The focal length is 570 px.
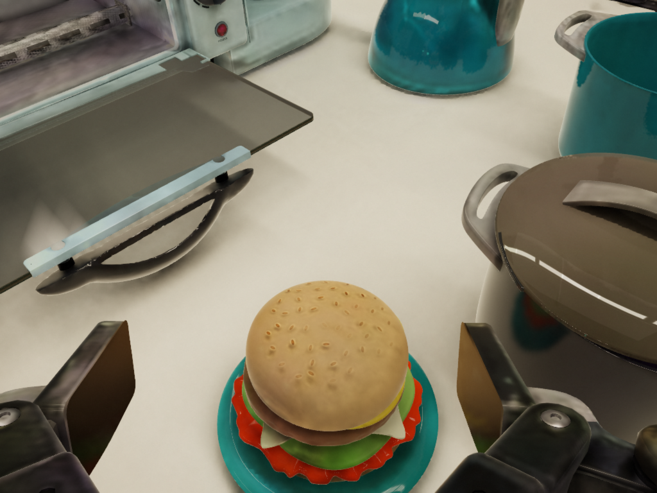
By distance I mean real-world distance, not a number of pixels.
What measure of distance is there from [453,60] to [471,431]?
0.367 meters

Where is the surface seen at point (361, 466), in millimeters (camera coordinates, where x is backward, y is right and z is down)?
(-226, 13, 87)

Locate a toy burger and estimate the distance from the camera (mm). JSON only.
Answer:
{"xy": [329, 346], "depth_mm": 210}

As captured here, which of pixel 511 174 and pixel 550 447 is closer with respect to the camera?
pixel 550 447

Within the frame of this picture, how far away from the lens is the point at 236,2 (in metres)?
0.447

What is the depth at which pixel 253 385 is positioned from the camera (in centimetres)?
21.8

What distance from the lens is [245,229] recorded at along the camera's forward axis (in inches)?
14.15

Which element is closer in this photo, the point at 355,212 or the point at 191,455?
the point at 191,455

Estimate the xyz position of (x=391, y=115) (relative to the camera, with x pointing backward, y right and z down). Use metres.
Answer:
(-0.446, 0.049, -0.103)

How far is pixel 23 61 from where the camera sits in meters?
0.441

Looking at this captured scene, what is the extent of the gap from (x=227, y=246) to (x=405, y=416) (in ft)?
0.531

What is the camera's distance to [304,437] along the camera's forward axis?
0.215 metres

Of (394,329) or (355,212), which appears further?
(355,212)

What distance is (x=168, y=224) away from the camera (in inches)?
14.33

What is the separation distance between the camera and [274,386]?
0.682 feet

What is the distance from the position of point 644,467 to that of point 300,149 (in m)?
0.348

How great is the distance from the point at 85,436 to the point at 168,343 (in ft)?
0.601

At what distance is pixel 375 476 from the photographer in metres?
0.241
